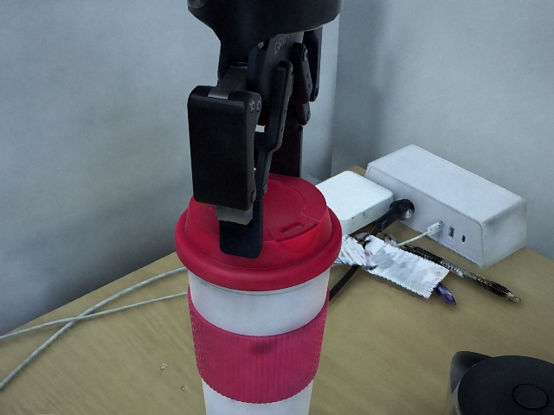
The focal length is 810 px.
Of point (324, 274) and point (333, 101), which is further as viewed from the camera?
point (333, 101)

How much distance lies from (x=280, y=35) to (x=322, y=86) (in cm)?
61.6

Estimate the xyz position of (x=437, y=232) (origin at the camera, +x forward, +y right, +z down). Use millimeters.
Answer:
(905, 180, 28)

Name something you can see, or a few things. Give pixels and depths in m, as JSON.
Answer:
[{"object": "white power strip", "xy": [461, 205], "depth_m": 0.876}, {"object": "black pen", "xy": [476, 277], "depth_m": 0.844}, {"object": "purple pen", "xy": [447, 295], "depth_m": 0.817}, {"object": "black cable", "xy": [338, 289], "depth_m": 0.825}]

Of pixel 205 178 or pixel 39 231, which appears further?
pixel 39 231

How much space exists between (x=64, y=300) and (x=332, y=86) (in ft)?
1.371

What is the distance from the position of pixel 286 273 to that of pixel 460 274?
0.470 m

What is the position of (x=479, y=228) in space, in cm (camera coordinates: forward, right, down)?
(85.4, 21.4, 2.2)

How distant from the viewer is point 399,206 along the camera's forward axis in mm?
914

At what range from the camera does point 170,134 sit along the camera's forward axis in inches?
33.69

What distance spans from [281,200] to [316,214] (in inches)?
1.15

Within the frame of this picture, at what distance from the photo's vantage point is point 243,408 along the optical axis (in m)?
0.495

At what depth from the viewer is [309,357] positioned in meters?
0.485

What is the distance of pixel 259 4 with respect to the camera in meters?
0.353

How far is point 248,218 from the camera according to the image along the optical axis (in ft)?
1.309

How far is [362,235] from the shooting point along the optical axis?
0.873m

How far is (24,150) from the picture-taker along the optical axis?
74.1cm

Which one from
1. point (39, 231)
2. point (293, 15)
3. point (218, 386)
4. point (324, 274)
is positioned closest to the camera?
point (293, 15)
